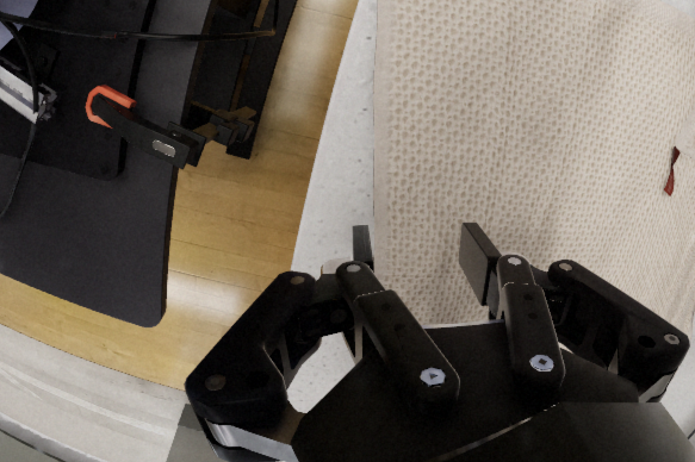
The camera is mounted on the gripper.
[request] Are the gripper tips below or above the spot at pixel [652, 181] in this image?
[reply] Below.
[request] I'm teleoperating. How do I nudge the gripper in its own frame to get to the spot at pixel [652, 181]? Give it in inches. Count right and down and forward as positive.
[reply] 7.0, -0.8, 1.6
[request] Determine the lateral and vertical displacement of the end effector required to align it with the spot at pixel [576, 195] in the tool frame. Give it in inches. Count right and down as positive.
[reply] 4.3, -0.4
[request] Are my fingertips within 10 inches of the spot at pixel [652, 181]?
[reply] Yes.
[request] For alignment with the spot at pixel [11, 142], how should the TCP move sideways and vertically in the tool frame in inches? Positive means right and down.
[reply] -13.1, -2.4
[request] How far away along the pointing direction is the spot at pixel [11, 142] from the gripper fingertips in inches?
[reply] 4.0
